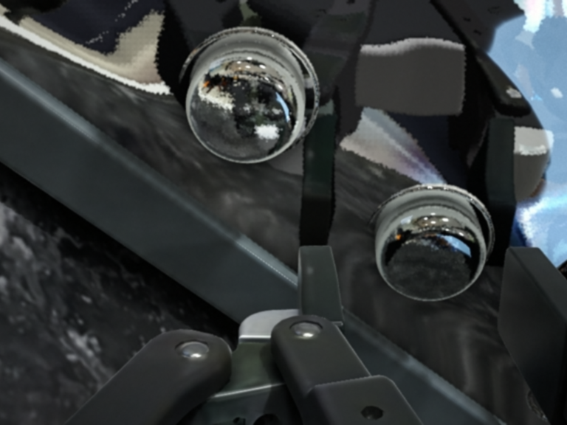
the point at (x=541, y=127) z distance from camera: 16.6 centimeters.
the point at (x=517, y=25) camera depth: 15.4 centimeters.
depth to the point at (x=349, y=327): 19.1 centimeters.
depth of the point at (x=337, y=30): 15.5 centimeters.
the point at (x=8, y=319) distance from viewpoint: 15.8 centimeters.
measured depth of the point at (x=268, y=200): 17.6 centimeters.
the point at (x=102, y=117) distance to camera: 16.6 centimeters.
